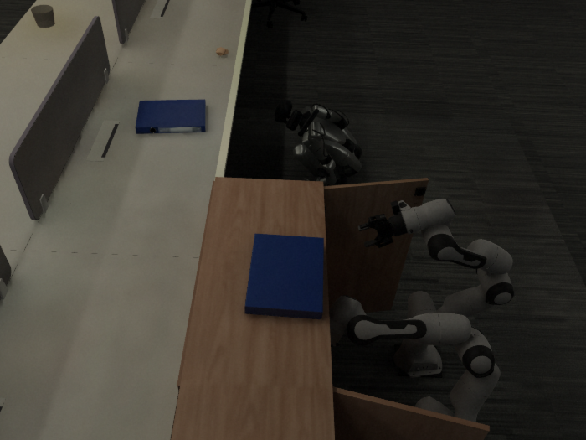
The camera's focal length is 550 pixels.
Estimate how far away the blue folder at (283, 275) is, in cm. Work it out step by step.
Actual size ≈ 22.9 cm
Opposite edges: (249, 273), (323, 278)
Size in pixels = √((323 - 249)² + (278 - 273)²) = 74 px
Depth = focal length × actual size / size in pixels = 550 × 22.9 / 74 = 170.2 cm
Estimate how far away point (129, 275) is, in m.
1.949
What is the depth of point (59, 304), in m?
1.851
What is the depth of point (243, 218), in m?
1.961
